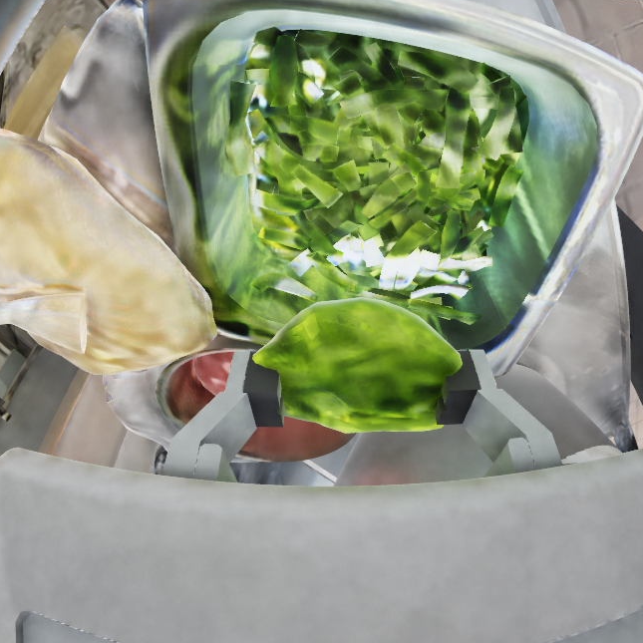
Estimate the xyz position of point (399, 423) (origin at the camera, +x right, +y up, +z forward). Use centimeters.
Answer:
(2.5, -3.3, 12.4)

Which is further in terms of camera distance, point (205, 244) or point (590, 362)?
point (590, 362)

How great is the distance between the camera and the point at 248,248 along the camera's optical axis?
7.24 inches

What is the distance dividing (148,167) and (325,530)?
133 millimetres

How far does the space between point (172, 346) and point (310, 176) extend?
3.49 inches

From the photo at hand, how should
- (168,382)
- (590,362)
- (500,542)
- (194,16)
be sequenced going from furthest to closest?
(590,362)
(168,382)
(194,16)
(500,542)

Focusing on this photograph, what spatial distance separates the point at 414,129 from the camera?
0.446 ft

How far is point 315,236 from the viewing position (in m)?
0.168

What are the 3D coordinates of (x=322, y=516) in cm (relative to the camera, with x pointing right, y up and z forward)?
(0.0, -3.8, 7.0)

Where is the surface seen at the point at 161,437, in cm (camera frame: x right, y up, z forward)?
(-10.7, -7.8, 24.4)

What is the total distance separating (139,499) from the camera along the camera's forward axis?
7.1 centimetres

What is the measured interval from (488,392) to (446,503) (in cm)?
4.1

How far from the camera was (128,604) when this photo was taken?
55 millimetres

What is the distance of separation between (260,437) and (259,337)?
0.367 feet

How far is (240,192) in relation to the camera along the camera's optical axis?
16.9 cm

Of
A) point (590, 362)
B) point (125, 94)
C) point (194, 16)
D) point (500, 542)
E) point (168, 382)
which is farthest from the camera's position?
point (590, 362)

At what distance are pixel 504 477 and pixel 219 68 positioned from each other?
0.151m

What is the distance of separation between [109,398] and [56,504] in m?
0.180

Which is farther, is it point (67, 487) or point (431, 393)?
point (431, 393)

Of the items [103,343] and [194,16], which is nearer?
[194,16]

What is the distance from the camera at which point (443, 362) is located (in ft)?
0.339

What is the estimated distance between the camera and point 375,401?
11.5 cm

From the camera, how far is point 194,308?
0.491ft
